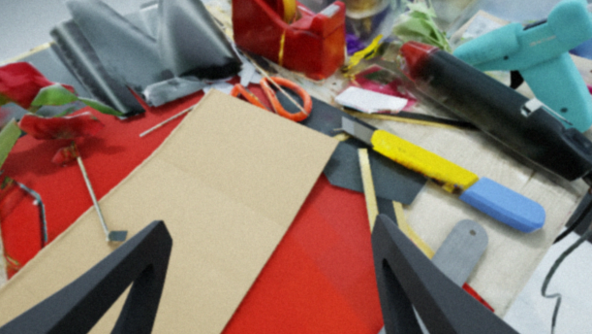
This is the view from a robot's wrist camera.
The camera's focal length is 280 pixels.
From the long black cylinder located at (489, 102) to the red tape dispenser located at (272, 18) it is 26.5 cm.
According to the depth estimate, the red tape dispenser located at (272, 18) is 34.8 cm from the camera.
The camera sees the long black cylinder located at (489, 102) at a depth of 28.7 cm.
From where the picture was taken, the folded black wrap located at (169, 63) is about 36.0 cm away.
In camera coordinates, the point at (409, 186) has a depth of 26.7 cm.
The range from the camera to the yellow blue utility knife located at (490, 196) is 24.4 cm.
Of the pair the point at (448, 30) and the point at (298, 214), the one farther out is the point at (448, 30).
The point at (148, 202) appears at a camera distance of 25.6 cm.
